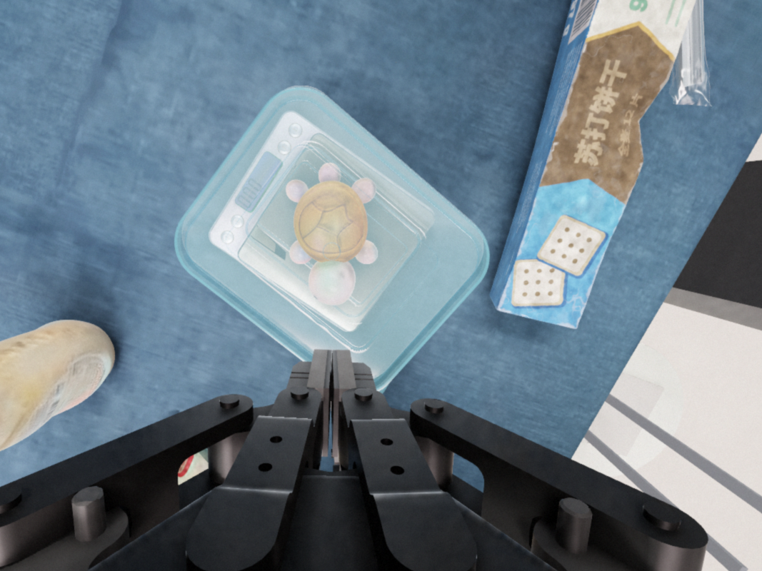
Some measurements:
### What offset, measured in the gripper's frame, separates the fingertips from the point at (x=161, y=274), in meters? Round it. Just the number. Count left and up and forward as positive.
[+0.12, +0.02, +0.15]

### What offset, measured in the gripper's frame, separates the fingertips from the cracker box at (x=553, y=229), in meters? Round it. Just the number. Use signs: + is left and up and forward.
[-0.13, +0.05, +0.10]

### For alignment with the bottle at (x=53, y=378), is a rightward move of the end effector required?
no

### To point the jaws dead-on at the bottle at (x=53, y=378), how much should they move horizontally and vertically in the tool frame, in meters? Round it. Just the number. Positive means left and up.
[+0.16, -0.03]

